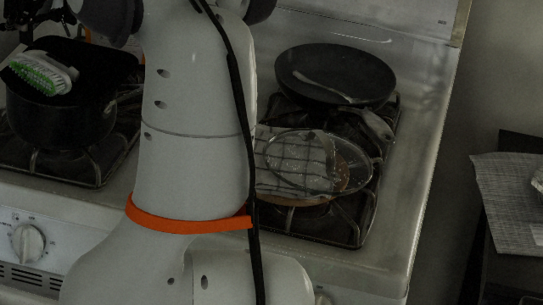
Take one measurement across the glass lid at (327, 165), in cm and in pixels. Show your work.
Real size ≈ 16.7 cm
Edge pixels: (267, 141), (368, 182)
Size in the image = √((368 − 267)² + (182 − 141)²) = 109 px
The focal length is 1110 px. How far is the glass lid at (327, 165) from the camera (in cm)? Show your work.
Distance from the camera = focal length × real size ÷ size in the image = 1110 × 16.7 ÷ 109 = 170.1 cm
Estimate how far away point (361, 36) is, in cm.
197.2
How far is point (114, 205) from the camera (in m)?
1.607
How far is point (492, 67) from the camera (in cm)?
218.1
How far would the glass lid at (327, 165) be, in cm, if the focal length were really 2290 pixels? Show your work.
Distance from the camera = focal length × real size ÷ size in the image = 2290 × 16.7 ÷ 109 = 350.9 cm
